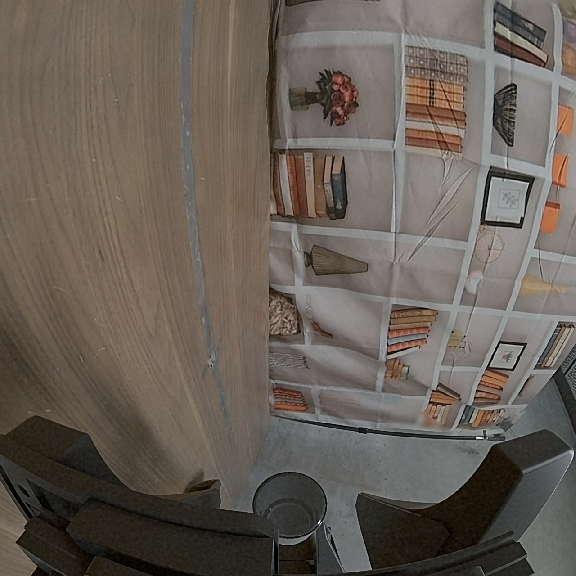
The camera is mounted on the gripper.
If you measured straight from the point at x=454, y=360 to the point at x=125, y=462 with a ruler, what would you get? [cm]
around 73.7 cm
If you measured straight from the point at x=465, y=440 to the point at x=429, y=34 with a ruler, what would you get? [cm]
around 133.1 cm
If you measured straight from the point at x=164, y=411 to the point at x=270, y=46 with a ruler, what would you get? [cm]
around 58.3 cm
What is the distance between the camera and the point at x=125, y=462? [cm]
around 25.0 cm
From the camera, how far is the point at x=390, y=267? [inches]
around 22.0 in
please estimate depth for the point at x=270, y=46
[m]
around 0.366 m
